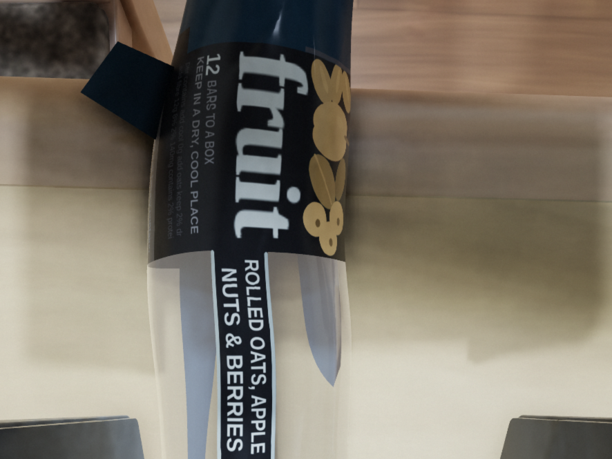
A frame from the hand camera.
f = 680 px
Input: How far ahead, along the approach direction, is the snack bar wrapper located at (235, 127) from the gripper fingers?
Output: 3.6 cm
Input: Is my end effector aligned on pixel (340, 49) inside 2 cm?
Output: no
Input: Please check if the fingers are aligned to the snack bar wrapper within 2 cm.
Output: no
Input: From this vantage point, how far off is pixel (340, 49)?
Output: 12.4 cm
Input: Determine the axial distance between the fingertips and pixel (356, 451).
Output: 1.6 cm
Input: Determine the left-right offset of pixel (356, 451) from the fingertips.
Output: right by 0.8 cm
